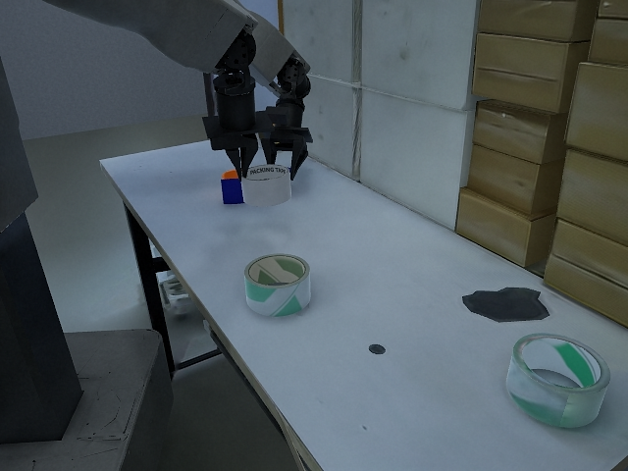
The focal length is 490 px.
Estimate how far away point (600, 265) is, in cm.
63.9
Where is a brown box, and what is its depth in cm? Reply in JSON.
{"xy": [494, 225], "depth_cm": 79.1}
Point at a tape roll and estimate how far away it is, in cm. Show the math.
Location: (262, 182)
Edges: (242, 187), (290, 183)
Apparent size = √((290 − 242)² + (187 − 183)²) = 48 px
Physical size ≈ 8.0 cm
Depth = focal length × physical size ÷ apparent size = 490 × 8.0 ÷ 48 = 81.7 cm
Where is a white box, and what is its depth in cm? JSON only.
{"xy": [428, 136], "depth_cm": 86.9}
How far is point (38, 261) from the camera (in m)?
0.83
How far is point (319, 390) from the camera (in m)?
0.55
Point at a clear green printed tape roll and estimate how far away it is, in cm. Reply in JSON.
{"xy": [582, 363], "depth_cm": 53.4}
